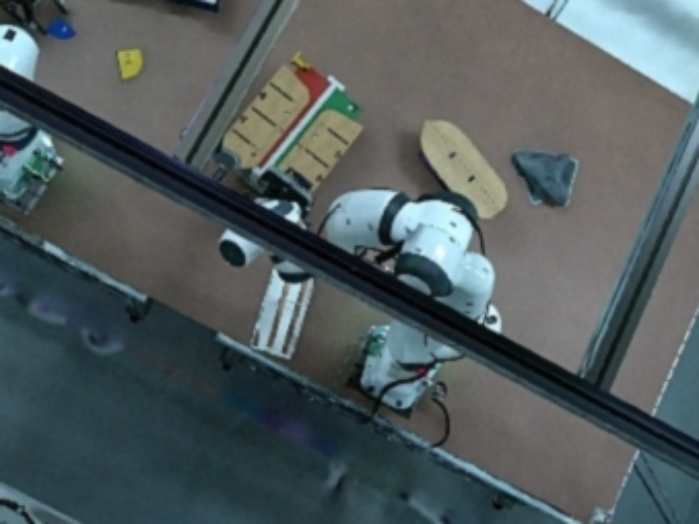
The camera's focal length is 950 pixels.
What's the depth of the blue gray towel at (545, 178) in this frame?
Its depth is about 2.51 meters.
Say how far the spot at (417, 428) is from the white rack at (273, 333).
Around 0.46 meters.
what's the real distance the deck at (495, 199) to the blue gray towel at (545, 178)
0.18 meters or so.
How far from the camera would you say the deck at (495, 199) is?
Maybe 2.42 meters.
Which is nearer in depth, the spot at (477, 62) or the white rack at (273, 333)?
The white rack at (273, 333) is nearer the lens.
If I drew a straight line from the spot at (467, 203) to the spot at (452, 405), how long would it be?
It's about 0.78 meters.
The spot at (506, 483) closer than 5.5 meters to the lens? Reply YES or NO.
YES.
